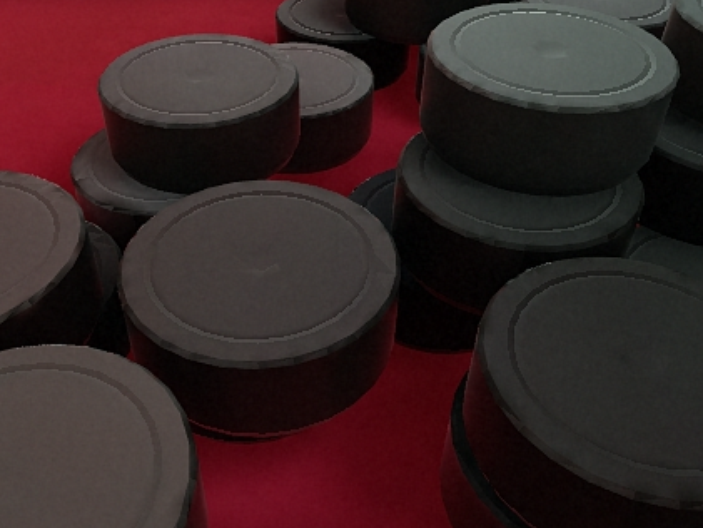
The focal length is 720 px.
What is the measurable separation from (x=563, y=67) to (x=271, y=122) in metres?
0.046

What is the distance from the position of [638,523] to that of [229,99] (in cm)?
8.5

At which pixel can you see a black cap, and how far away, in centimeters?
(543, 114), 9.2 centimeters

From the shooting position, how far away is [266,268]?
0.287 feet

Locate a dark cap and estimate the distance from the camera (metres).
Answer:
(14, 483), 0.064 metres

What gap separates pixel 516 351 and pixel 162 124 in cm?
6.6

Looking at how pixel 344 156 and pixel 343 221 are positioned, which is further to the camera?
pixel 344 156

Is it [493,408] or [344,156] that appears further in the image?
[344,156]

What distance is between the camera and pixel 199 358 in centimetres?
7.6

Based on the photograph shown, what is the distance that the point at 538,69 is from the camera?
0.324 ft

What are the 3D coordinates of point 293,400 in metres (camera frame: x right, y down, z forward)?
(-0.007, 0.015, 0.080)

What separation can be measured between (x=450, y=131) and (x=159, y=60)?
2.28 inches

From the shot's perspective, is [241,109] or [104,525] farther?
[241,109]

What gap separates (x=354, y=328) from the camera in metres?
0.080

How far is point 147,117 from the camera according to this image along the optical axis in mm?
113

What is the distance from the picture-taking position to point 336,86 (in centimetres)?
15.1

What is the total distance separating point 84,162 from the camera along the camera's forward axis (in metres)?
0.127

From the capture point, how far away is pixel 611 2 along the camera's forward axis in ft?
0.503

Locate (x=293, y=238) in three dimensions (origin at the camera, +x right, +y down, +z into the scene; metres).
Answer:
(-0.008, -0.003, 0.092)
